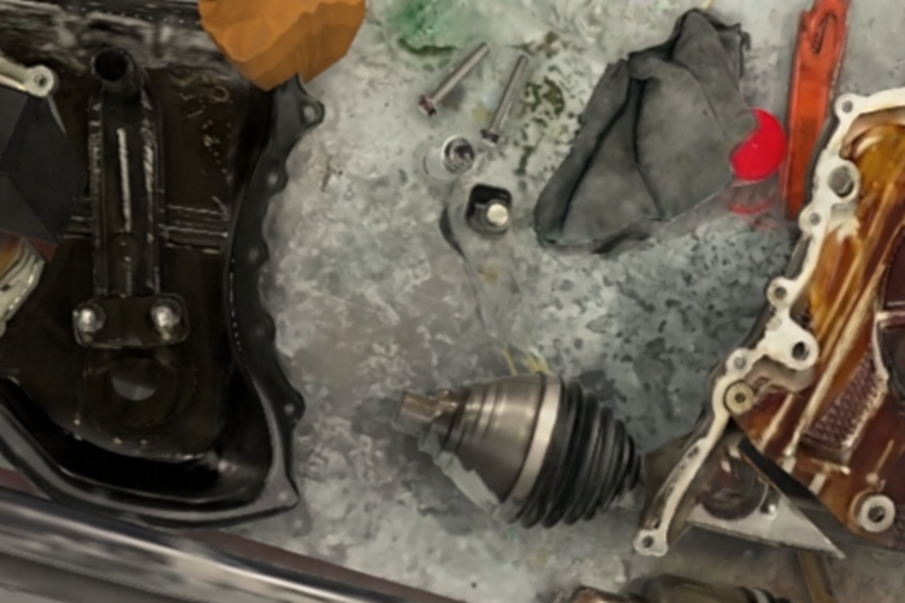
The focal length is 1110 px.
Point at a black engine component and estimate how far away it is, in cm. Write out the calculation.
Pixel: (135, 359)
Edges: (96, 53), (145, 426)
Span in pixels = √((145 − 96)² + (426 − 53)²) = 376 px
Physical span ≈ 23.2 cm
Distance = focal length × physical span / span in pixels = 1110 × 23.2 / 376 = 68.5 cm
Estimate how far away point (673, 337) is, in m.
0.818
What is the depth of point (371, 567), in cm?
78.7
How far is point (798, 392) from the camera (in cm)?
70.7
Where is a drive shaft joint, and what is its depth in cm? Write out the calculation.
Pixel: (478, 434)
Edges: (439, 465), (633, 437)
Span in pixels = √((633 − 439)² + (465 − 437)²) = 196 px
Physical span ≈ 13.3 cm
Distance = focal length × physical span / span in pixels = 1110 × 13.3 / 196 = 75.3 cm
